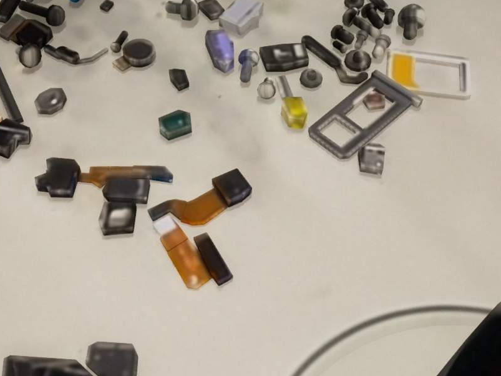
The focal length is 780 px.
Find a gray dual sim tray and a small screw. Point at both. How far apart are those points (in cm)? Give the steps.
Gray dual sim tray: pixel (408, 99), depth ≈ 24.2 cm
Small screw: pixel (246, 59), depth ≈ 25.1 cm
Offset across the image ≈ 5.2 cm
Depth offset = 25.1 - 24.2 = 0.9 cm
Total distance = sqrt(offset across the image^2 + depth offset^2) = sqrt(5.2^2 + 0.9^2) = 5.3 cm
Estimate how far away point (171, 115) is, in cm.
24.2
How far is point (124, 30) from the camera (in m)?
0.26
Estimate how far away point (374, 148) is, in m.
0.23
